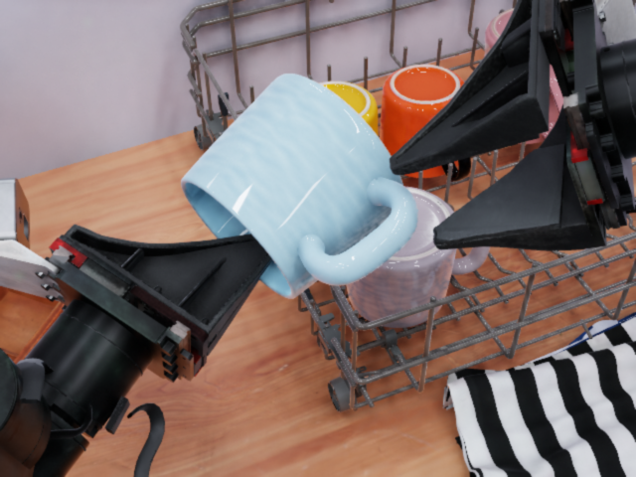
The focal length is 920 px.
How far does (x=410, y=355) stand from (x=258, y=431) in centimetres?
15.8

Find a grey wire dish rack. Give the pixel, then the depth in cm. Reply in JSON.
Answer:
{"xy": [343, 397], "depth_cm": 77.3}

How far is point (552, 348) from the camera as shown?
0.849 m

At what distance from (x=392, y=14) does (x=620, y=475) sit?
0.576m

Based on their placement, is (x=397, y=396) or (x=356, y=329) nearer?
(x=356, y=329)

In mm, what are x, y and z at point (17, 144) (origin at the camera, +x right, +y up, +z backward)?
(-324, 101, -989)

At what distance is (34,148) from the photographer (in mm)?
1001

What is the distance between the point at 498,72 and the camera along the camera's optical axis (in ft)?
1.503

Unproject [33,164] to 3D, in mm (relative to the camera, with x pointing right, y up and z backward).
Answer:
(-315, 82, -1015)

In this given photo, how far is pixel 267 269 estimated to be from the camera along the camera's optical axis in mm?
543

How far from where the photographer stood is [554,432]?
0.763 meters

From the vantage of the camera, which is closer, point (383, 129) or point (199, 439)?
point (199, 439)

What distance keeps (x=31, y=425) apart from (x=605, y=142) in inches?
11.65

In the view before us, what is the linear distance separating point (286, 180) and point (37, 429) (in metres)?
0.171

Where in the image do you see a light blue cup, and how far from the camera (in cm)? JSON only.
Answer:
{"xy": [321, 155], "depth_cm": 47.1}

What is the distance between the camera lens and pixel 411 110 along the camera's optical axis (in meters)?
0.888

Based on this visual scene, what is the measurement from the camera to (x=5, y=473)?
413 millimetres

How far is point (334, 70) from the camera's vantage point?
1.103m

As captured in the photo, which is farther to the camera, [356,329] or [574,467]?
[574,467]
